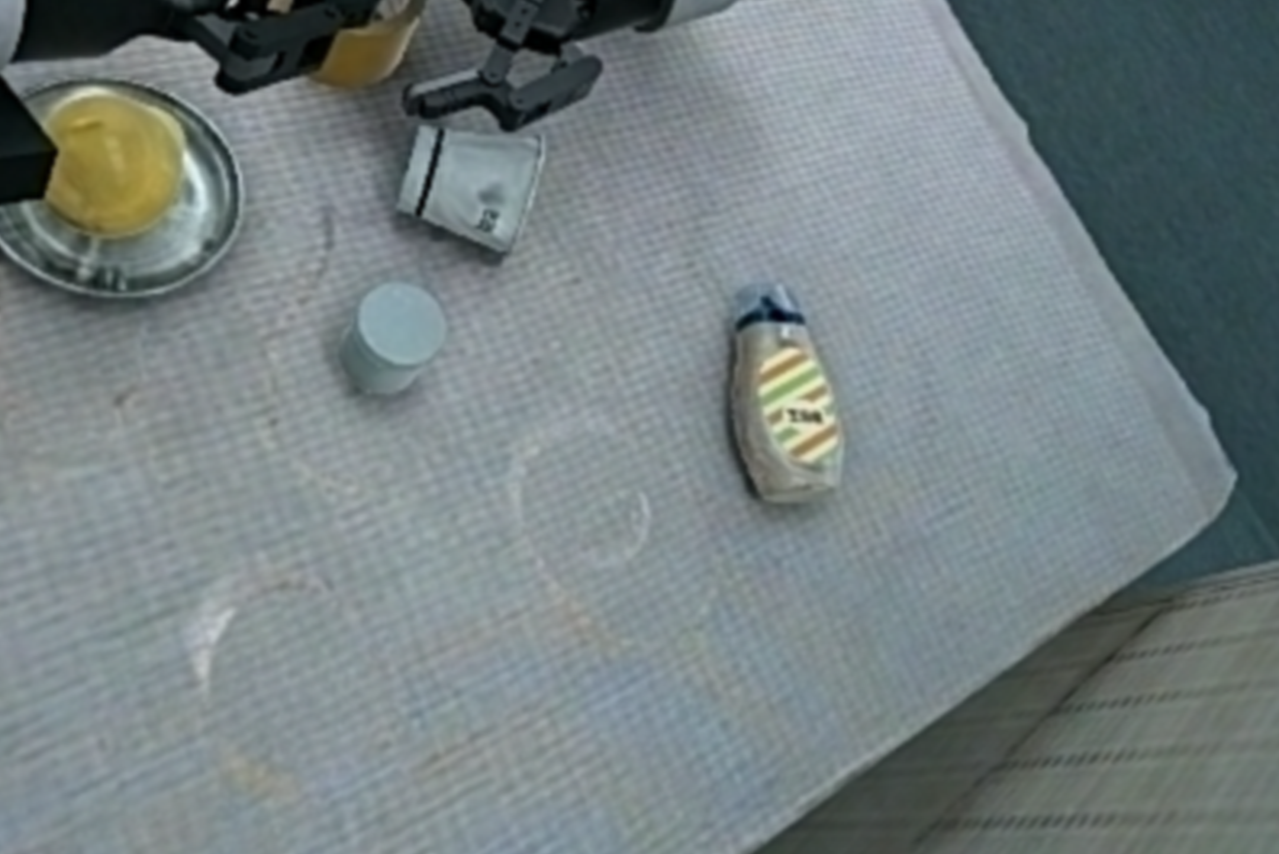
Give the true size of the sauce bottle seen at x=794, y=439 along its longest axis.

roughly 12.7 cm

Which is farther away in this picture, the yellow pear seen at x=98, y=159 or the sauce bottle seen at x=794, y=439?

the sauce bottle

